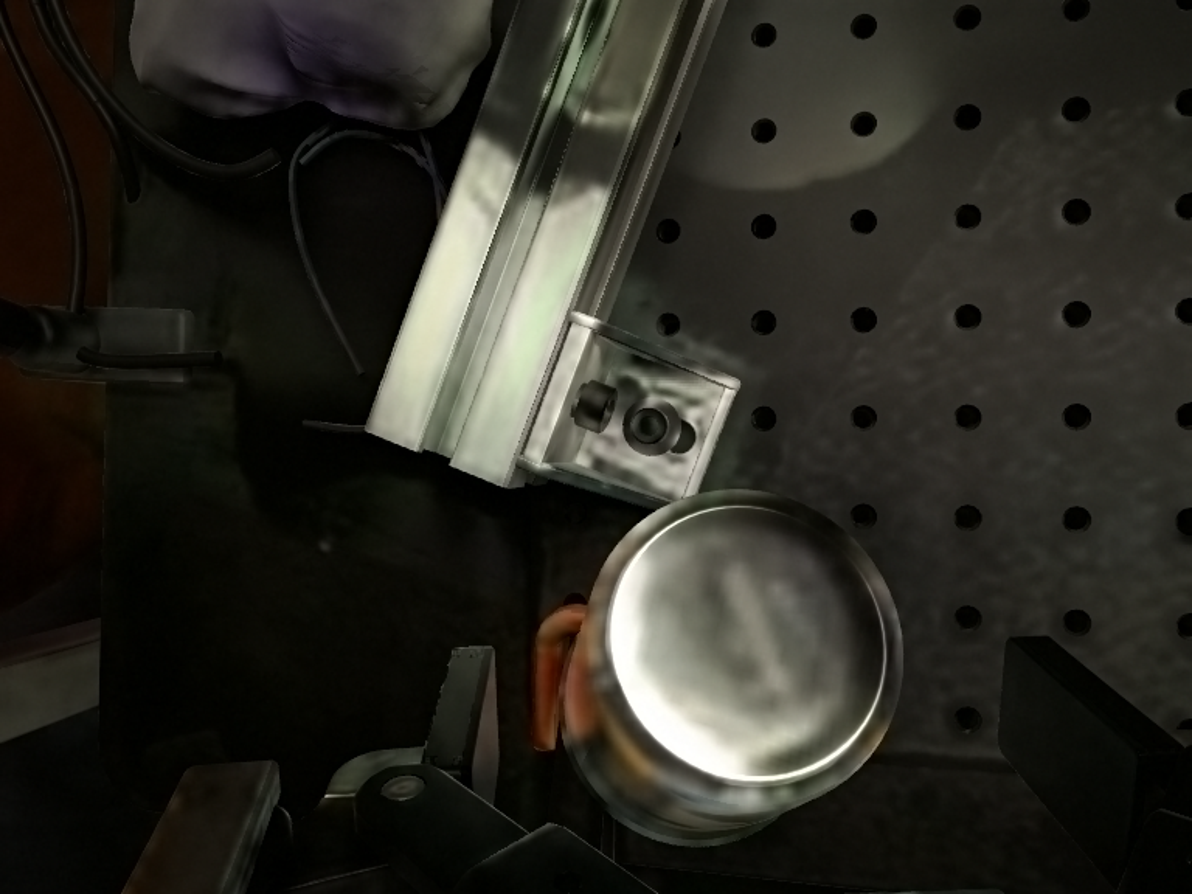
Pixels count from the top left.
| the metallic cylinder width (real) | 5.0 cm |
| depth to the metallic cylinder | 14.9 cm |
| the crumpled bag depth (from camera) | 24.0 cm |
